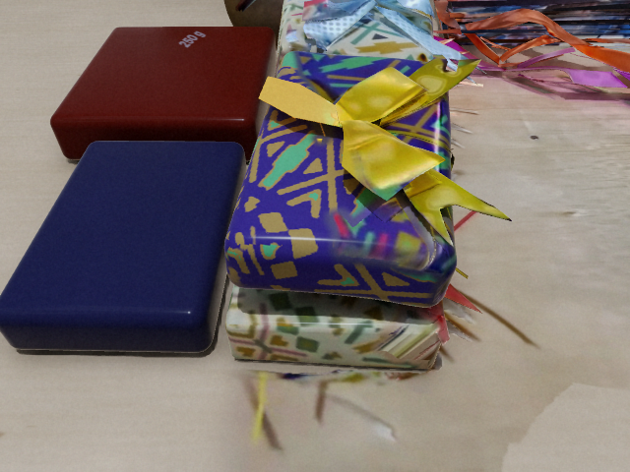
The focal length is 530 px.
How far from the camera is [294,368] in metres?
0.263

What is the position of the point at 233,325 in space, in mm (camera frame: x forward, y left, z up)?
(245, 38, -42)

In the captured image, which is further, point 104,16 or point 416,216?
point 104,16

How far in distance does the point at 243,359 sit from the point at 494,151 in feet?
0.794

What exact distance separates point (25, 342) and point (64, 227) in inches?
2.50

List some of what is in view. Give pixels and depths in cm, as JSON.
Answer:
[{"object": "purple ribbon strips", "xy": [599, 79], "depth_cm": 42.6}, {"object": "dark blue box", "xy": [110, 268], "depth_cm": 26.5}, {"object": "purple gift", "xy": [301, 172], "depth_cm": 23.5}, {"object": "orange ribbon strips", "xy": [614, 58], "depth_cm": 44.5}]

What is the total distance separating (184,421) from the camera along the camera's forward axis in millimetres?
244

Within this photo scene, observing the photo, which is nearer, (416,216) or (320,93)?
(416,216)

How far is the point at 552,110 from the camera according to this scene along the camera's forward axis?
42.7 centimetres

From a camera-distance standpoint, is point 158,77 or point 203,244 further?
point 158,77

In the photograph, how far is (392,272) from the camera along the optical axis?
213mm

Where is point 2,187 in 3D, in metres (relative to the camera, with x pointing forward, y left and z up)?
(0.368, 0.218, 0.034)

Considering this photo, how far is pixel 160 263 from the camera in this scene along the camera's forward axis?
0.268 metres

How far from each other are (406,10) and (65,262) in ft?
0.922

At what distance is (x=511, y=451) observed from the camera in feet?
0.761

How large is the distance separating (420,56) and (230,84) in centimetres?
13.7

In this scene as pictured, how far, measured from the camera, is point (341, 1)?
0.343 meters

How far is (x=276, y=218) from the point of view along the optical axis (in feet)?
0.711
